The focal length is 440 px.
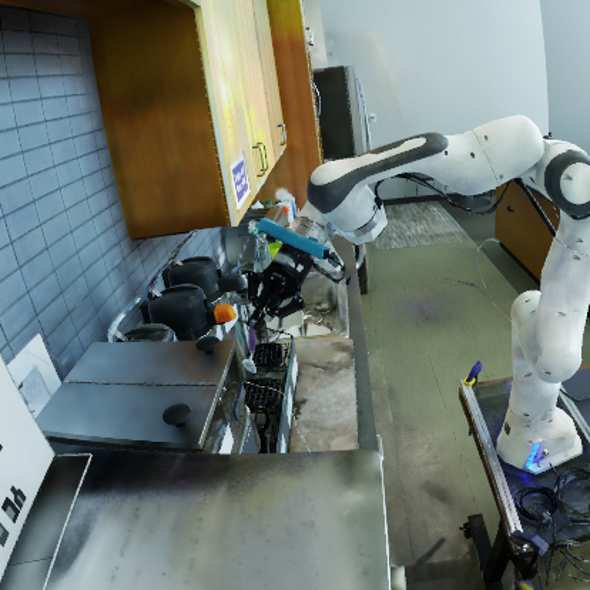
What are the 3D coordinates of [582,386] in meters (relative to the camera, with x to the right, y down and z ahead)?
(0.836, 0.284, 1.098)

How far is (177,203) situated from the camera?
1078 millimetres

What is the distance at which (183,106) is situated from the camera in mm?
967

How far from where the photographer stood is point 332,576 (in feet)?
0.859

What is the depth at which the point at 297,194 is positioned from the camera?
8.466ft

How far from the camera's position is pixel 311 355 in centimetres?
136.6

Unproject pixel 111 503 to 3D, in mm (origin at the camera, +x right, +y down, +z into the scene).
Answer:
(-161, 185, 340)

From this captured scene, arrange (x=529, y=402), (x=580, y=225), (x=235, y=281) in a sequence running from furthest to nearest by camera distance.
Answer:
(x=235, y=281), (x=529, y=402), (x=580, y=225)

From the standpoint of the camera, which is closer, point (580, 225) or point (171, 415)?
point (171, 415)

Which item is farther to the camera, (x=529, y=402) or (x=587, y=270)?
(x=529, y=402)

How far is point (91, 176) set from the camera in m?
0.952

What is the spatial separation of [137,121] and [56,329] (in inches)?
21.22

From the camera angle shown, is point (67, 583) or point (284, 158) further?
point (284, 158)

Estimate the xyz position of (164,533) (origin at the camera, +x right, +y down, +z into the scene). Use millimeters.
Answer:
(-104, 191, 310)

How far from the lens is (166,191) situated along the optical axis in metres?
1.066

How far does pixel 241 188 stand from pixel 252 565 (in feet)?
3.356

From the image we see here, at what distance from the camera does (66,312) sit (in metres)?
0.829

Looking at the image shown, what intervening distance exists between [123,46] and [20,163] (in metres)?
0.427

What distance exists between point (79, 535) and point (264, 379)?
803 mm

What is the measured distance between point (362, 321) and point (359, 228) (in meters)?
0.768

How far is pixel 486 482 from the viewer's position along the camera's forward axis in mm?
1738

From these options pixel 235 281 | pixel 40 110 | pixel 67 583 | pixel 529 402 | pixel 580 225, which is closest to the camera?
pixel 67 583

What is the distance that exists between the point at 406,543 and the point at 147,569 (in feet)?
5.248
